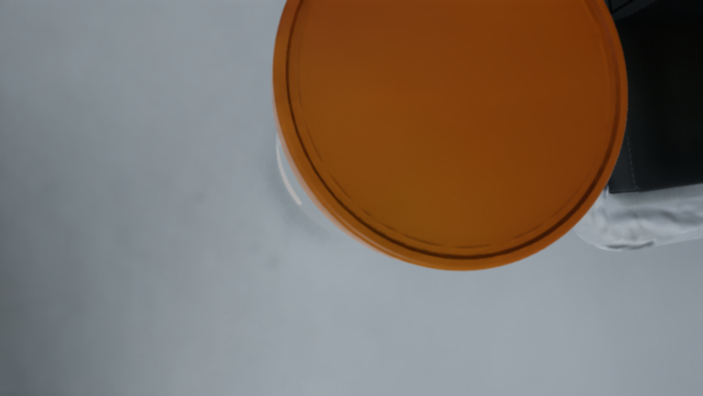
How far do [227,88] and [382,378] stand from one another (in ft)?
0.48

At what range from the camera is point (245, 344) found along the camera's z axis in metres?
0.19

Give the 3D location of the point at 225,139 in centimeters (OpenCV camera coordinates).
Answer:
(-5.5, -2.6, 19.1)

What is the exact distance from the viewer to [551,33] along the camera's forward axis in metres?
0.09

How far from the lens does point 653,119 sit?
0.20 m

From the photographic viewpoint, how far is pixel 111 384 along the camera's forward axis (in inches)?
7.04

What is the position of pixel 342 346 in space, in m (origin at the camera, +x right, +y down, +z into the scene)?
(-0.004, 0.067, 0.197)

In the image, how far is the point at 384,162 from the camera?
84mm

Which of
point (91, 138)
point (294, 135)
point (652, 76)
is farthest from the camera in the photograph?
point (652, 76)

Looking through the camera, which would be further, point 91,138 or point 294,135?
point 91,138

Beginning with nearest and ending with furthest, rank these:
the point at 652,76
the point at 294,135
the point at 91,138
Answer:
1. the point at 294,135
2. the point at 91,138
3. the point at 652,76

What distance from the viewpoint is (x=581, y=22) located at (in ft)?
0.31

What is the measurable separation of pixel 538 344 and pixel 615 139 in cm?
15.2

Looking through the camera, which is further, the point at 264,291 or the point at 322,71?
the point at 264,291

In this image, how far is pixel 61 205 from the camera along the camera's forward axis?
0.18 metres

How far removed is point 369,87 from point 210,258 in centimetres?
13.1

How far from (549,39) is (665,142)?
0.508 ft

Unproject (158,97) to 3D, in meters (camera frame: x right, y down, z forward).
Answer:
(-0.083, -0.043, 0.187)

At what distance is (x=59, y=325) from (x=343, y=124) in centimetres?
16.3

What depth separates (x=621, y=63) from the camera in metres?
0.09

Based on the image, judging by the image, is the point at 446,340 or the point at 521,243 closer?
the point at 521,243

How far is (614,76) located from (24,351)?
22.1 centimetres

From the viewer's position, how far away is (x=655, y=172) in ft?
0.67
